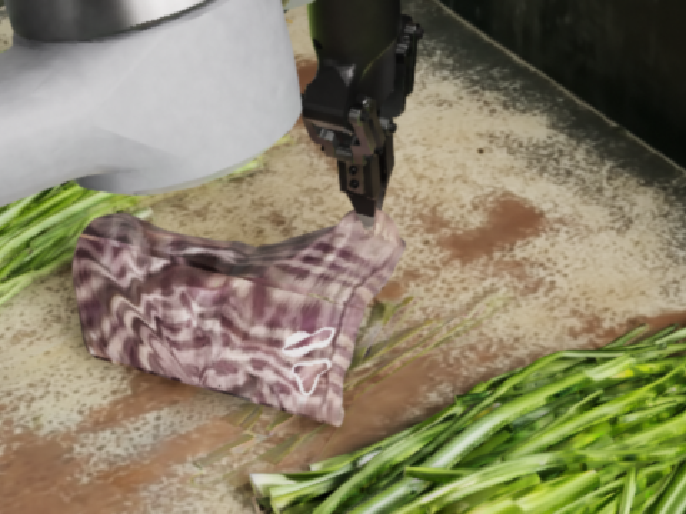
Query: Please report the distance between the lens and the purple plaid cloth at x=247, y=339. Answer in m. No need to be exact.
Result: I'd estimate 1.3 metres.
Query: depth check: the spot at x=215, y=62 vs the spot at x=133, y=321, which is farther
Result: I think the spot at x=133, y=321.
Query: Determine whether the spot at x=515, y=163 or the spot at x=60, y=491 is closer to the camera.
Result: The spot at x=60, y=491 is nearer.
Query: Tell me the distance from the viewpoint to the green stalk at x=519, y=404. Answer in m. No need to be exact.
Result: Roughly 1.2 metres.
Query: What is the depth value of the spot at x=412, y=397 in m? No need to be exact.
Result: Looks like 1.3 metres.
